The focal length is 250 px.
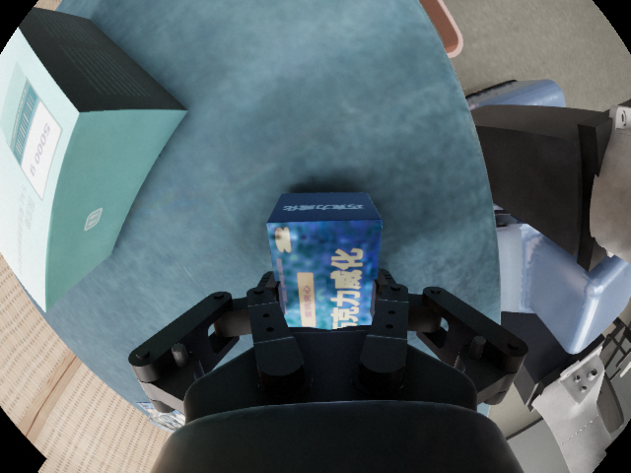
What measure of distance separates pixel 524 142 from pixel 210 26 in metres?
0.338

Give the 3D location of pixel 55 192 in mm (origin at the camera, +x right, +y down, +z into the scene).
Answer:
(-117, -20, 68)

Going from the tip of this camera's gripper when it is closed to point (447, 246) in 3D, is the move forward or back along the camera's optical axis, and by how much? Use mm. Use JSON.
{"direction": "forward", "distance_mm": 25}

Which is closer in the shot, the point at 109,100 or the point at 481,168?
the point at 109,100

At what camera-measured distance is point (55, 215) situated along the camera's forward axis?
7.6 centimetres

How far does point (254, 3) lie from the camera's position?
10.8cm

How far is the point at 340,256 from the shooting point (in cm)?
12.0

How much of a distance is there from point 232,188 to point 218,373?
0.128m

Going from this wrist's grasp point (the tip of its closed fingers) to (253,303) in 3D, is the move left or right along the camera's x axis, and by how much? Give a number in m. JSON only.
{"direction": "left", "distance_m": 0.033}

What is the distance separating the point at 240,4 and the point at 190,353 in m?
0.196

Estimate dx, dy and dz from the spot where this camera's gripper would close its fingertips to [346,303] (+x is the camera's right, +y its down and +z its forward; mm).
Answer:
(10, 9, -21)

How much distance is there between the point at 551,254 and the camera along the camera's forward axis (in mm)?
279

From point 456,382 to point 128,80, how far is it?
0.662 feet

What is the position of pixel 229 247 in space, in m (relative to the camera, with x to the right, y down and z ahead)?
(-0.065, 0.009, 0.183)

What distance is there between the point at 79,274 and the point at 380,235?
0.742ft

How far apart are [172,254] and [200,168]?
81 millimetres

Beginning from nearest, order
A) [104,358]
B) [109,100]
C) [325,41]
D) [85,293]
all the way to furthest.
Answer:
[109,100]
[325,41]
[85,293]
[104,358]

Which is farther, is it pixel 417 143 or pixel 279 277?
pixel 417 143

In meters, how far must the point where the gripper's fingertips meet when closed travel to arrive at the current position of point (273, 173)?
0.076

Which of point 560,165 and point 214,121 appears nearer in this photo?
point 214,121

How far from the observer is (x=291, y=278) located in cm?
12.6

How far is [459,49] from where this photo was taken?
521 millimetres

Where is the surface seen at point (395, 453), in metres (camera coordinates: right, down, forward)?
(0.008, 0.023, 0.018)

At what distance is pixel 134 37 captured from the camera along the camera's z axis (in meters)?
0.110

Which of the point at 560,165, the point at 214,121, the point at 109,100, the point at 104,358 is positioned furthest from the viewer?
the point at 104,358

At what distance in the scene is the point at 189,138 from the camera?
0.148 meters

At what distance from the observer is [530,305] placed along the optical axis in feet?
1.253
